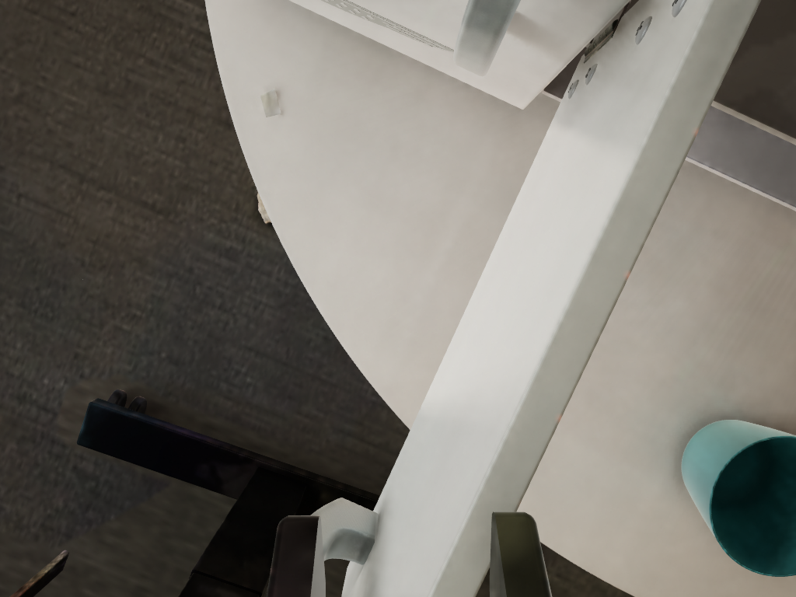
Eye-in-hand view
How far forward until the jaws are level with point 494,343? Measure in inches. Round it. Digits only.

4

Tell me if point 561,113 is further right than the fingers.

yes

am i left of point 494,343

yes

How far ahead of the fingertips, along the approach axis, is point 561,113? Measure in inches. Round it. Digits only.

8

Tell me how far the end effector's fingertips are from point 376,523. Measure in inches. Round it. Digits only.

7

